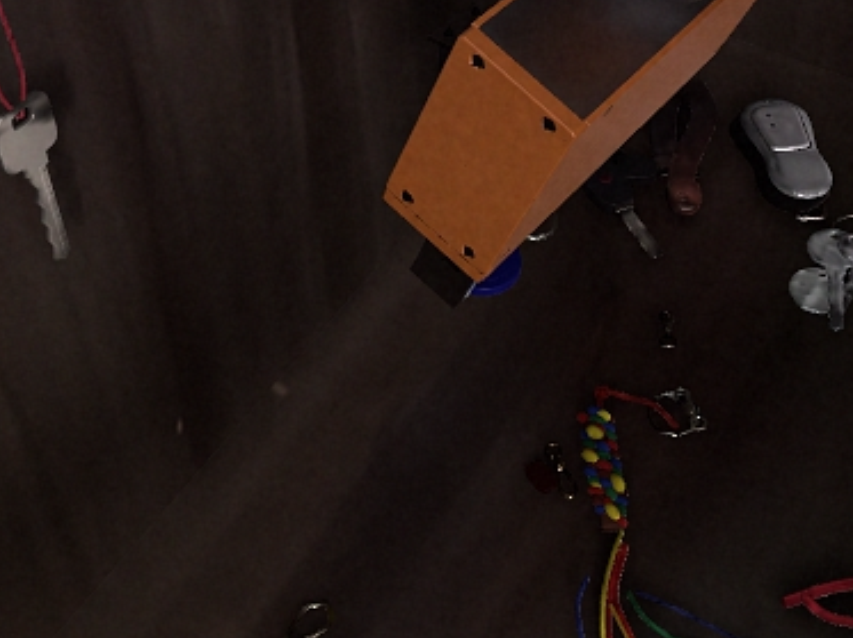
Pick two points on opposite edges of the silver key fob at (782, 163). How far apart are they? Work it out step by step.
Real size: about 4.1 cm
Edge pixels: (754, 178), (816, 145)
Apparent size = sqrt((816 - 754)^2 + (178 - 145)^2) = 70 px
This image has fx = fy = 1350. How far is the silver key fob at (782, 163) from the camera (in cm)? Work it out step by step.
Depth = focal length * real size / apparent size = 1350 * 4.1 / 70 = 79.1 cm
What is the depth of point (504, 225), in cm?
41.4
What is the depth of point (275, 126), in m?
0.581
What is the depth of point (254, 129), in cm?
56.7
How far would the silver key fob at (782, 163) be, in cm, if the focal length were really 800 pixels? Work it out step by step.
Depth = focal length * real size / apparent size = 800 * 4.1 / 70 = 46.9 cm
